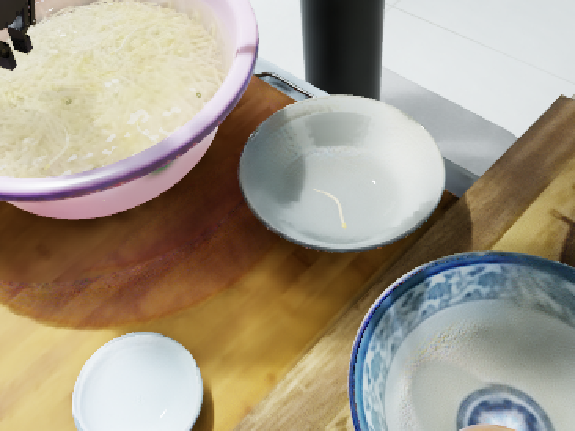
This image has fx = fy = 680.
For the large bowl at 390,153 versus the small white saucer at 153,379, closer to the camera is the small white saucer.
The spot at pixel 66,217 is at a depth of 613 mm.
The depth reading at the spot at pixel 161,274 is 597 mm.
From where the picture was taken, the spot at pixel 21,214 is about 643 mm away.
